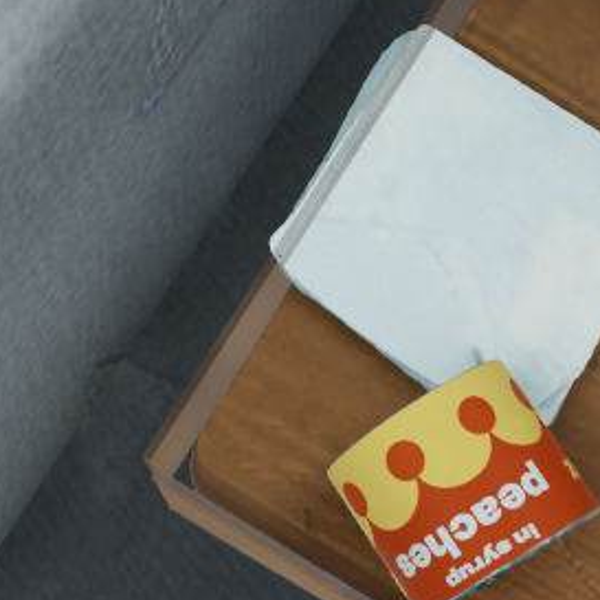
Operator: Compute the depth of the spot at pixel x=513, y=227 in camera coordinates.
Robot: Approximately 0.495 meters.
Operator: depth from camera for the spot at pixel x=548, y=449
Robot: Roughly 0.426 meters from the viewpoint.
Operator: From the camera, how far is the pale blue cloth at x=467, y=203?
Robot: Depth: 0.498 meters.
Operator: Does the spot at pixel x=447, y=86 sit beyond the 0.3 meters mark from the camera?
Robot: yes
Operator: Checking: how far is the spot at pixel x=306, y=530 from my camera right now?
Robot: I'd say 0.473 meters.
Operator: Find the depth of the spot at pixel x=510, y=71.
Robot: Roughly 0.519 meters from the viewpoint.
